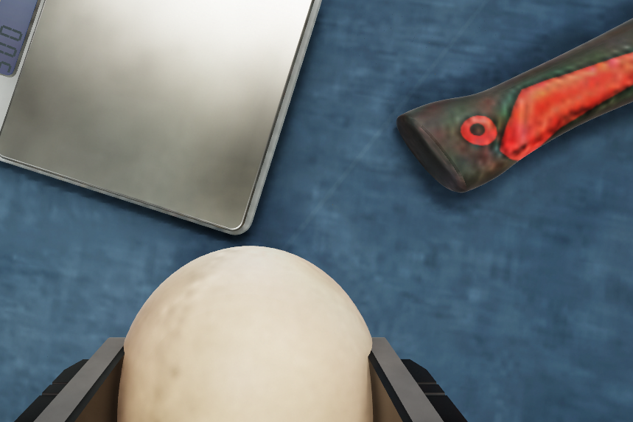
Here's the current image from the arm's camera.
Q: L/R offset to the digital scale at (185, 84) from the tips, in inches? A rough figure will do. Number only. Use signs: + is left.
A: +1
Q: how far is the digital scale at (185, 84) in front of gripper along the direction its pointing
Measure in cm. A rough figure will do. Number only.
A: 6
